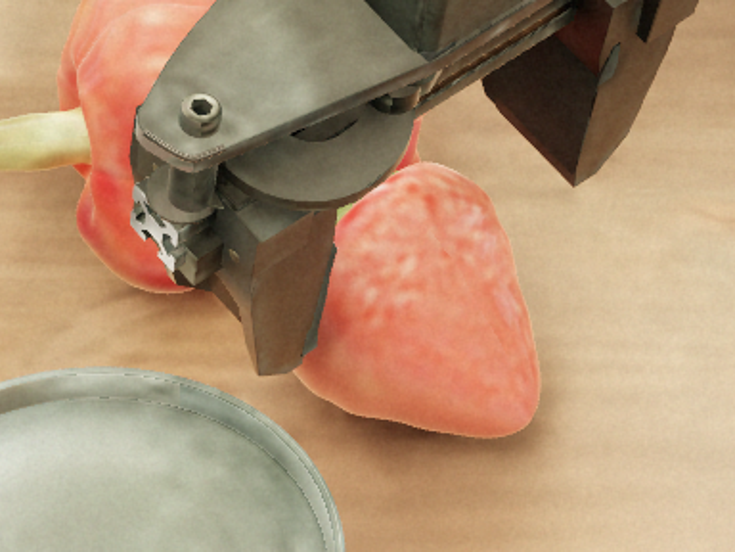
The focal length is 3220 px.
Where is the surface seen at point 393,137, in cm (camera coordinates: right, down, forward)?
(0.3, -1.9, 43.4)

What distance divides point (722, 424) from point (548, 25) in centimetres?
7.8

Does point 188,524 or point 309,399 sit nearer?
point 188,524

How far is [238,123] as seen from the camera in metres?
0.420

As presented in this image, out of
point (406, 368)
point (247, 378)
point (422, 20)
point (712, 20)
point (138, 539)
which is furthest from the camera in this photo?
point (712, 20)

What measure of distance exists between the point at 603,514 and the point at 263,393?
0.059 m

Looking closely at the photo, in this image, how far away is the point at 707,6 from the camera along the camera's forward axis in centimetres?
57.3

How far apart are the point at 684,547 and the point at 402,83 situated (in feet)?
0.328

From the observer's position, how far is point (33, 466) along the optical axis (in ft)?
1.324

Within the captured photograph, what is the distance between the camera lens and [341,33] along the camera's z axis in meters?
0.430

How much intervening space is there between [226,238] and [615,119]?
8.0 centimetres

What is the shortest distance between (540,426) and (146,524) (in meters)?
0.123

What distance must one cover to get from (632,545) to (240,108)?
0.109 m

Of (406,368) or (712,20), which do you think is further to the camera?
(712,20)

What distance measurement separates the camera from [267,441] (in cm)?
40.3

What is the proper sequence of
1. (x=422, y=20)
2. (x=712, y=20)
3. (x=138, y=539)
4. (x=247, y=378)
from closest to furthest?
1. (x=138, y=539)
2. (x=422, y=20)
3. (x=247, y=378)
4. (x=712, y=20)

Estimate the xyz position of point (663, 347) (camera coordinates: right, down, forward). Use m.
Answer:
(0.048, 0.012, 0.518)

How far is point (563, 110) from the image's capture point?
1.600ft

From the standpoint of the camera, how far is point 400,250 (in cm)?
48.0

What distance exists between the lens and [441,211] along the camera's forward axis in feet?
1.591

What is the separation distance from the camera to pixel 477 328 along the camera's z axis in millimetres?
485

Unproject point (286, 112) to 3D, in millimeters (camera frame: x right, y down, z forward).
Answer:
(-11, -21, 422)

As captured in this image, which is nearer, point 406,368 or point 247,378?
point 406,368
